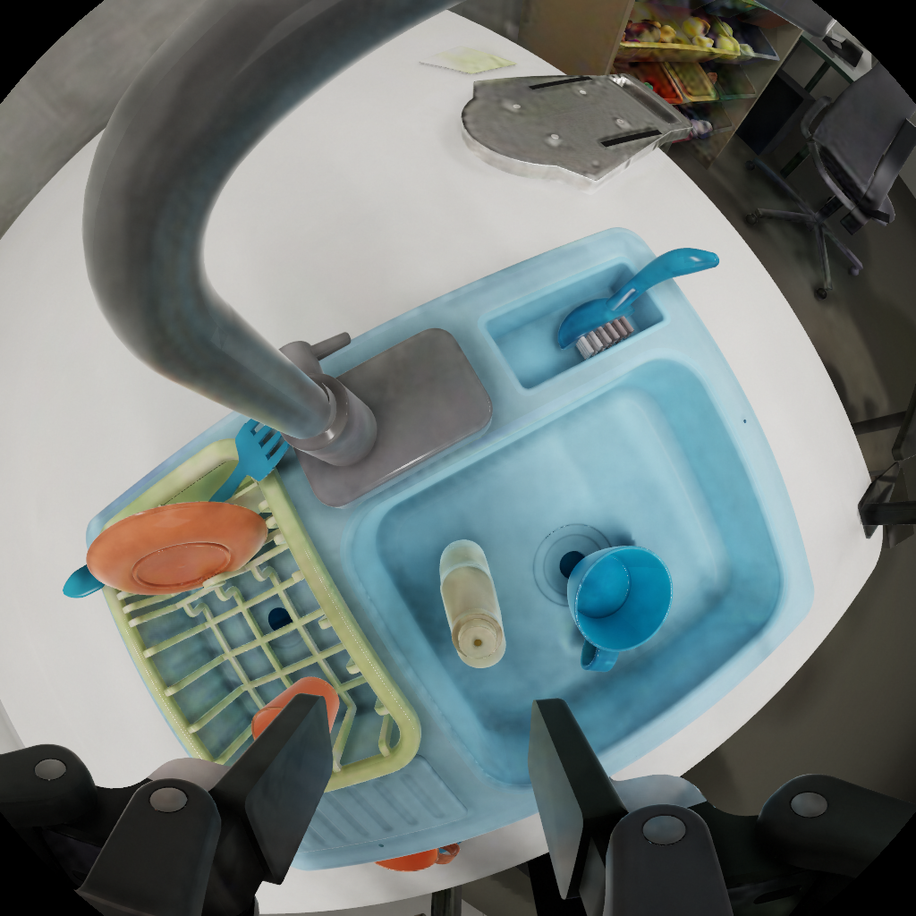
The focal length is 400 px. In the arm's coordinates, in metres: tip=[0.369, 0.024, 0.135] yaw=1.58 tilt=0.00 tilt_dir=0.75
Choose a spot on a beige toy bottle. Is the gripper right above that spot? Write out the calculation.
Beige toy bottle: at (469, 597)
Spot straight below the gripper: (447, 585)
Gap right in the picture ≈ 0.010 m
Gap up in the picture ≈ 0.013 m (measured parallel to the ground, though from here the point appears below the landing spot)
Picture right, in the arm's axes = (cos(yaw), sin(yaw)) = (cos(1.58), sin(1.58)) = (-0.009, 1.000)
Picture up, in the arm's axes = (-sin(yaw), cos(yaw)) = (-1.000, -0.009)
Move = gap right × picture right + gap up × picture up = 0.010 × (-0.009, 1.000) + 0.013 × (-1.000, -0.009) = (-0.013, 0.010) m
New position = tip + move = (0.369, 0.024) + (-0.013, 0.010) = (0.356, 0.034) m
Length of the move = √((-0.013)² + 0.010²) = 0.016 m
Lined up (within 0.02 m)? 0.016 < 0.02, so yes
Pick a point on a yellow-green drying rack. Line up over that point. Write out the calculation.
Yellow-green drying rack: at (266, 496)
Spot straight below the gripper: (447, 585)
Gap right in the picture ≈ -0.080 m
Gap up in the picture ≈ 0.052 m
Picture right, in the arm's axes = (cos(yaw), sin(yaw)) = (cos(1.58), sin(1.58)) = (-0.009, 1.000)
Picture up, in the arm's axes = (-sin(yaw), cos(yaw)) = (-1.000, -0.009)
Move = gap right × picture right + gap up × picture up = -0.080 × (-0.009, 1.000) + 0.052 × (-1.000, -0.009) = (-0.051, -0.080) m
New position = tip + move = (0.369, 0.024) + (-0.051, -0.080) = (0.318, -0.056) m
Length of the move = √((-0.051)² + (-0.080)²) = 0.095 m
Lined up to begin with (within 0.02 m)? 0.095 ≥ 0.02, so no
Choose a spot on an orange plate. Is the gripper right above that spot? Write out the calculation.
Orange plate: at (218, 530)
Spot straight below the gripper: (447, 585)
Gap right in the picture ≈ -0.098 m
Gap up in the picture ≈ 0.036 m
Picture right, in the arm's axes = (cos(yaw), sin(yaw)) = (cos(1.58), sin(1.58)) = (-0.009, 1.000)
Picture up, in the arm's axes = (-sin(yaw), cos(yaw)) = (-1.000, -0.009)
Move = gap right × picture right + gap up × picture up = -0.098 × (-0.009, 1.000) + 0.036 × (-1.000, -0.009) = (-0.035, -0.098) m
New position = tip + move = (0.369, 0.024) + (-0.035, -0.098) = (0.334, -0.074) m
Length of the move = √((-0.035)² + (-0.098)²) = 0.104 m
Lined up (within 0.02 m)? 0.104 ≥ 0.02, so no
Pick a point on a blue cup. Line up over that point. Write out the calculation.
Blue cup: at (611, 587)
Spot straight below the gripper: (447, 585)
Gap right in the picture ≈ 0.101 m
Gap up in the picture ≈ -0.005 m
Picture right, in the arm's axes = (cos(yaw), sin(yaw)) = (cos(1.58), sin(1.58)) = (-0.009, 1.000)
Picture up, in the arm's axes = (-sin(yaw), cos(yaw)) = (-1.000, -0.009)
Move = gap right × picture right + gap up × picture up = 0.101 × (-0.009, 1.000) + (-0.005) × (-1.000, -0.009) = (0.004, 0.101) m
New position = tip + move = (0.369, 0.024) + (0.004, 0.101) = (0.373, 0.125) m
Length of the move = √(0.004² + 0.101²) = 0.101 m
Lined up to begin with (within 0.02 m)? 0.101 ≥ 0.02, so no
